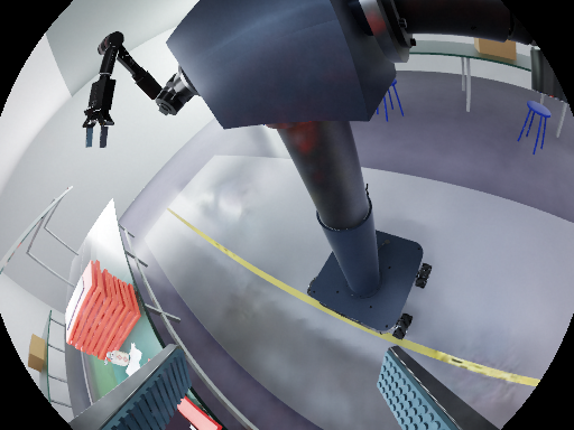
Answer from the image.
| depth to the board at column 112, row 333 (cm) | 62.4 |
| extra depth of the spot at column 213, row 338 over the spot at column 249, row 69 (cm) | 110.5 |
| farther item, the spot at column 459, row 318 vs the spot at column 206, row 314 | spot at column 206, row 314 |
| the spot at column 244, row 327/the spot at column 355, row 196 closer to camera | spot at column 355, row 196 |
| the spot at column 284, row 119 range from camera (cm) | 28.2 |
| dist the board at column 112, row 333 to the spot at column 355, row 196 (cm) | 115.4 |
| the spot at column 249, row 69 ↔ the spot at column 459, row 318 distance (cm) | 138.9 |
